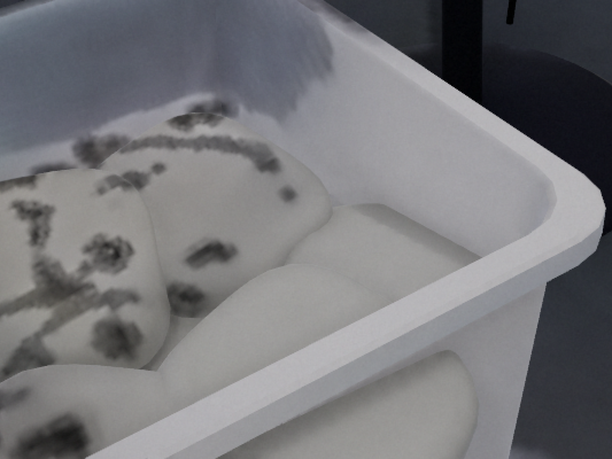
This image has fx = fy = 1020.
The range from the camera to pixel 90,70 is 58.9 cm.
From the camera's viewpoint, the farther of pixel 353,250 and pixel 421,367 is pixel 353,250.
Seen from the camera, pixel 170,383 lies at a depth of 36.9 cm.
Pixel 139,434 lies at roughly 32.4 cm from the camera.
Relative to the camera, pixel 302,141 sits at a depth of 57.4 cm.
